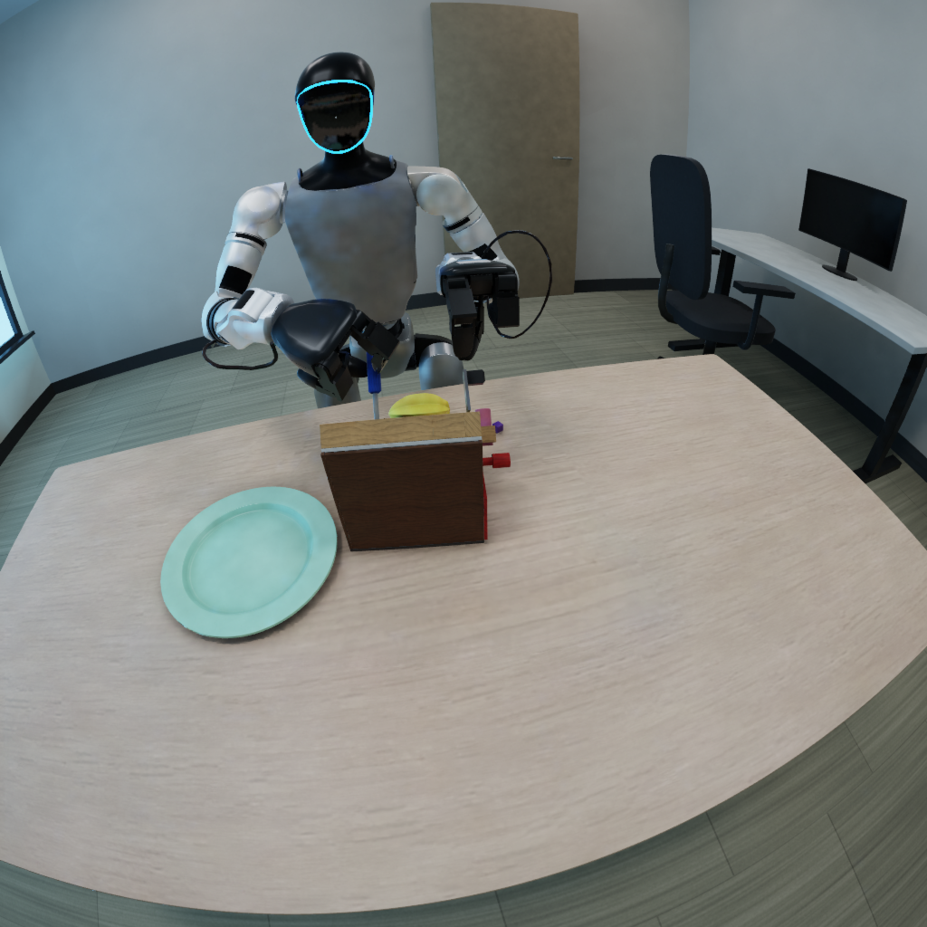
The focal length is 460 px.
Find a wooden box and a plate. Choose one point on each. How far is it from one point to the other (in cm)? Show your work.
Wooden box: pixel (438, 473), depth ≈ 47.8 cm
Plate: pixel (257, 586), depth ≈ 50.2 cm
Gap in the image plane ≈ 25.9 cm
Depth gap = 50.2 - 47.8 = 2.4 cm
Distance = √(gap in the image plane² + depth gap²) = √(25.9² + 2.4²) = 26.0 cm
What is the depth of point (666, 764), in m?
0.329
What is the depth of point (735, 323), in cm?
160.9
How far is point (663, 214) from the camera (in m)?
1.575
